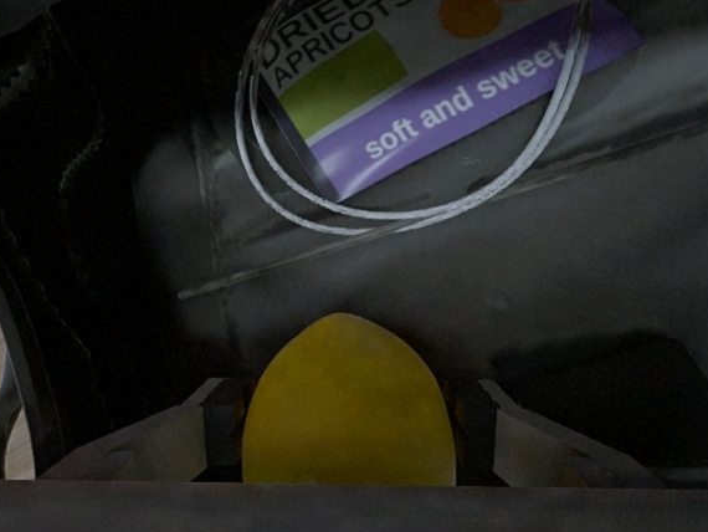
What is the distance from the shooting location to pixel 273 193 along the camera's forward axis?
0.131 metres

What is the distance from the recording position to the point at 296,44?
0.121m

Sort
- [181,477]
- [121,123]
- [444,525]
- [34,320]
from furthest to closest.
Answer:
[121,123]
[34,320]
[181,477]
[444,525]

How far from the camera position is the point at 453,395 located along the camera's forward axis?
0.081m

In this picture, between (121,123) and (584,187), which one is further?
(121,123)

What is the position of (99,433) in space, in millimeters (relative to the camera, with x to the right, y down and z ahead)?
(-87, 57, 89)

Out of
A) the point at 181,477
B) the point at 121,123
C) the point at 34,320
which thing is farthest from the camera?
the point at 121,123

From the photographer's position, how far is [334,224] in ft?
0.410

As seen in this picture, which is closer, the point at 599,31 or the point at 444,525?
the point at 444,525

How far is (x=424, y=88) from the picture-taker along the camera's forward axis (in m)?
0.109

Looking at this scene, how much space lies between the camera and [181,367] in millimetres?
130

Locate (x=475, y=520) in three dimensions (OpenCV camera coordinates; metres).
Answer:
(0.015, 0.032, 0.033)

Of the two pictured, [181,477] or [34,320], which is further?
[34,320]

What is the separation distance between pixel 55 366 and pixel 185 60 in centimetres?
15.8

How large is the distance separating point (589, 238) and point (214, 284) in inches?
6.38

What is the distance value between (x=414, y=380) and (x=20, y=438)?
0.317 m

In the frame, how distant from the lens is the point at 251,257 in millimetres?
129

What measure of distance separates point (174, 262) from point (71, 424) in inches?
2.91

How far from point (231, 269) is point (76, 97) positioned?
0.096m

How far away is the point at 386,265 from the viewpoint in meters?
0.117

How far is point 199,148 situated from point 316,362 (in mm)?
133

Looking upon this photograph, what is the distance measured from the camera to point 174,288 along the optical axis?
13.4 centimetres

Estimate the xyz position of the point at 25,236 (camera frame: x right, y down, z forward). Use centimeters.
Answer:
(-13.6, -1.2, 10.8)
